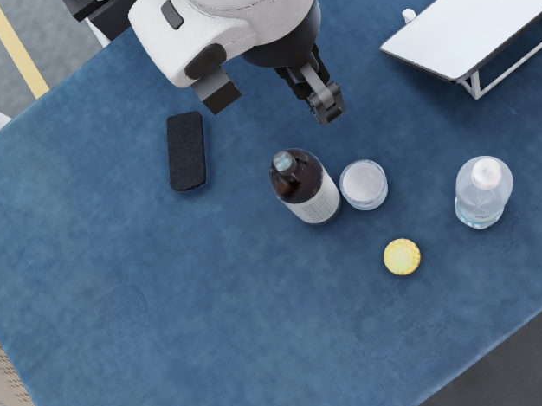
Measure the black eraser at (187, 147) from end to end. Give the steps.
Real size ≈ 11.8 cm
Endpoints: (185, 112), (191, 193)
Apparent size = sqrt((191 - 185)^2 + (193 - 112)^2) = 81 px
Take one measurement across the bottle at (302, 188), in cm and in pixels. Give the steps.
Real size ≈ 6.5 cm
Endpoints: (286, 205), (324, 168)
Apparent size = sqrt((324 - 286)^2 + (205 - 168)^2) = 53 px
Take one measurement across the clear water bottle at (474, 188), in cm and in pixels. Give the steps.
Real size ≈ 6.0 cm
Endpoints: (456, 180), (506, 202)
Apparent size = sqrt((506 - 456)^2 + (202 - 180)^2) = 55 px
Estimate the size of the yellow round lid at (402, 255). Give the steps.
Real size ≈ 4.8 cm
Endpoints: (402, 238), (402, 275)
Apparent size = 275 - 238 = 37 px
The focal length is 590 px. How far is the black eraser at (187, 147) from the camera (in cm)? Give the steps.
Depth = focal length * real size / apparent size = 590 * 11.8 / 81 = 86.0 cm
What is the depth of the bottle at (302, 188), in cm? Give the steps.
Depth = focal length * real size / apparent size = 590 * 6.5 / 53 = 72.4 cm
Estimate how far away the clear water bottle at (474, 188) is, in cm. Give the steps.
Depth = focal length * real size / apparent size = 590 * 6.0 / 55 = 64.4 cm
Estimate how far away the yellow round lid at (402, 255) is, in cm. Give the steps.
Depth = focal length * real size / apparent size = 590 * 4.8 / 37 = 76.5 cm
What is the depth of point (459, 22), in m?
0.712
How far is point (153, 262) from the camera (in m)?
0.846
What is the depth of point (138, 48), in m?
0.909
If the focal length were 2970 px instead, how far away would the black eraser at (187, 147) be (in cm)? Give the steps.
Depth = focal length * real size / apparent size = 2970 * 11.8 / 81 = 432.7 cm
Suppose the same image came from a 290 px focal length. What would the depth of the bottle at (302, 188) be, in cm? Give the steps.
Depth = focal length * real size / apparent size = 290 * 6.5 / 53 = 35.6 cm
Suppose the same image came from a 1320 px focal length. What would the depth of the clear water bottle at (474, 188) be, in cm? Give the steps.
Depth = focal length * real size / apparent size = 1320 * 6.0 / 55 = 144.0 cm
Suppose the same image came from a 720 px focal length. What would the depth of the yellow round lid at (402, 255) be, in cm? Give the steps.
Depth = focal length * real size / apparent size = 720 * 4.8 / 37 = 93.4 cm
